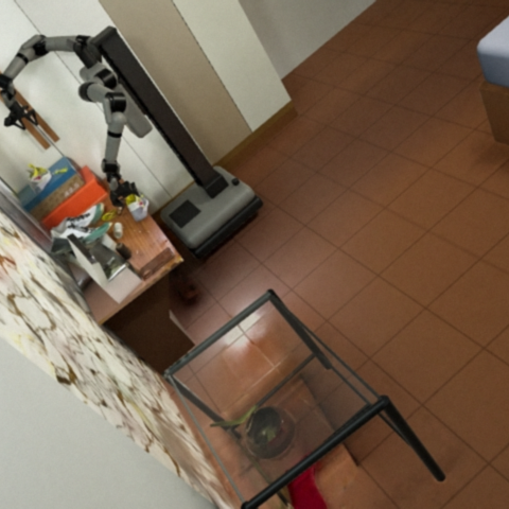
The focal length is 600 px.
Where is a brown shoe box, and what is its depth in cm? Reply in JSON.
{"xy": [73, 182], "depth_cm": 316.7}
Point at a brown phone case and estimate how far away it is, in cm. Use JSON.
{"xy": [159, 261], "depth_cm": 255.4}
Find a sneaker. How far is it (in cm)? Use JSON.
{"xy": [34, 179], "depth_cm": 308.4}
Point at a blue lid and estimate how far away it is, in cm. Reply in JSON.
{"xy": [31, 203], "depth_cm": 311.2}
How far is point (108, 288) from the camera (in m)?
2.458
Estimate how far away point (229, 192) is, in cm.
330.5
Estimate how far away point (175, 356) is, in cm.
288.5
